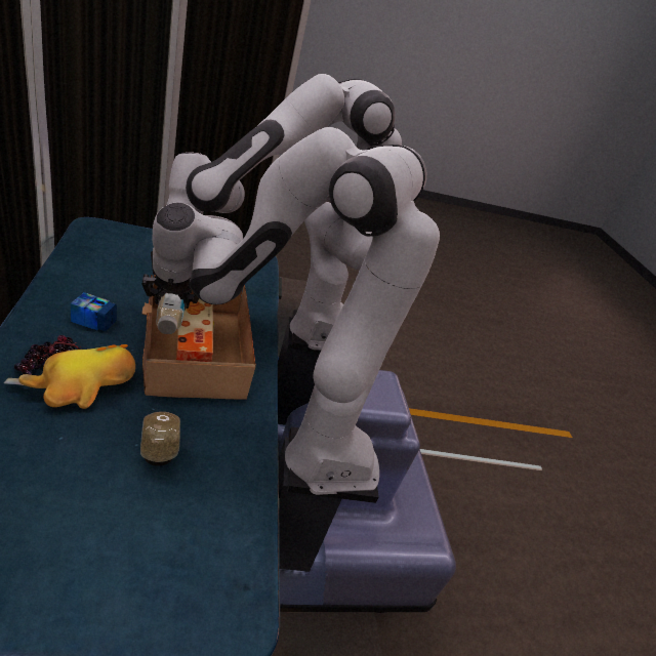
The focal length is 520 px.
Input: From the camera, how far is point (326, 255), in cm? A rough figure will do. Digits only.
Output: 145
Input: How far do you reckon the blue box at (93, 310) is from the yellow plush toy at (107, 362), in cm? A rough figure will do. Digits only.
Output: 23
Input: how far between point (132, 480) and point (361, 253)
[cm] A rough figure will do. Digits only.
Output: 74
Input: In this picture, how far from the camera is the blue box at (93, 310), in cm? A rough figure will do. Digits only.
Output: 135
